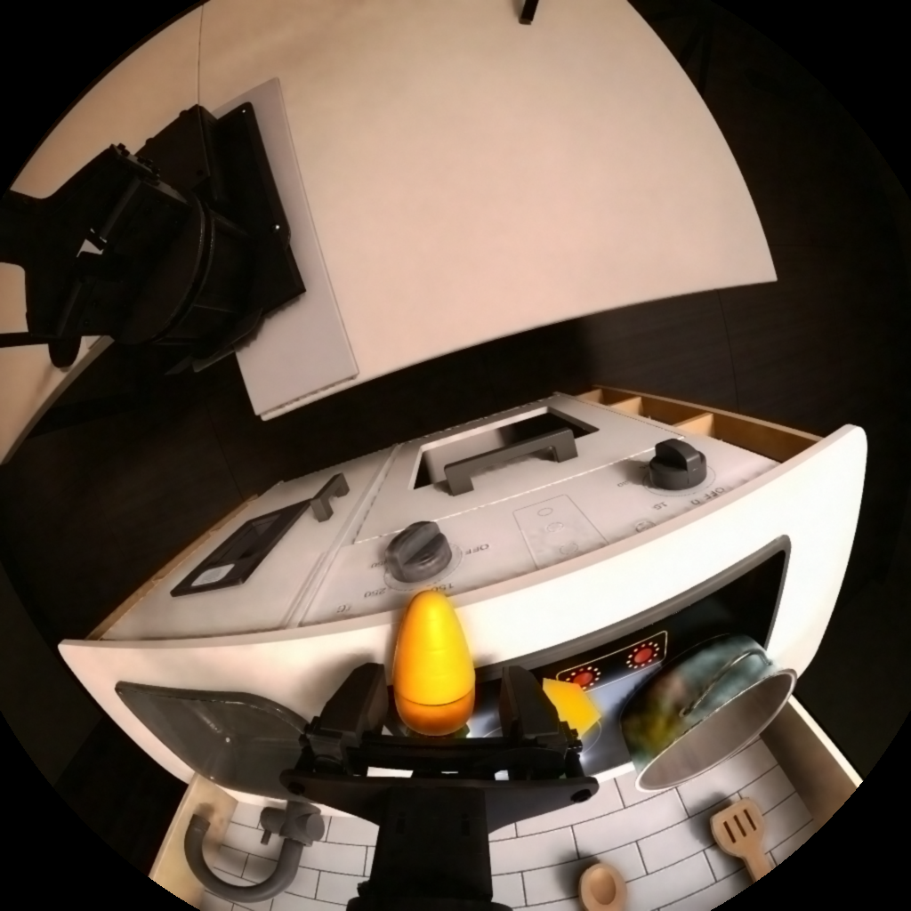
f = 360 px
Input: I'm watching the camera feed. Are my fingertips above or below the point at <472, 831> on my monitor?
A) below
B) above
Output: B
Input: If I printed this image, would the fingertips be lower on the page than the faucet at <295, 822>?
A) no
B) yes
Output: A
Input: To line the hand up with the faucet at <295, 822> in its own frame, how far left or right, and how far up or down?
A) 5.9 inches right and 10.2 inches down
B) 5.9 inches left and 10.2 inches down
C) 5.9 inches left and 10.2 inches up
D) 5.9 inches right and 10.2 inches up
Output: B
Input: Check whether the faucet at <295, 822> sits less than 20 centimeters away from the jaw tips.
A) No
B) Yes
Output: A
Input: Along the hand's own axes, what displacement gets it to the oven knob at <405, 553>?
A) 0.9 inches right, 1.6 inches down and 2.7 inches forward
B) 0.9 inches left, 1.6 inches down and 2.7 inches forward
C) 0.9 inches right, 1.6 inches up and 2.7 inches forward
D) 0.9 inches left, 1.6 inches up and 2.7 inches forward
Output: D
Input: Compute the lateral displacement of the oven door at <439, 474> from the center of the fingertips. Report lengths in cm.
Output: 1.3 centimeters left
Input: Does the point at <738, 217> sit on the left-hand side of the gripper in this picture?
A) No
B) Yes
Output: A
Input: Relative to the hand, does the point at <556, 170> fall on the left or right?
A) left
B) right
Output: B
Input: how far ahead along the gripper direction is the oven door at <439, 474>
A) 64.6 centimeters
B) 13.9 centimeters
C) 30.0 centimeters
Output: C
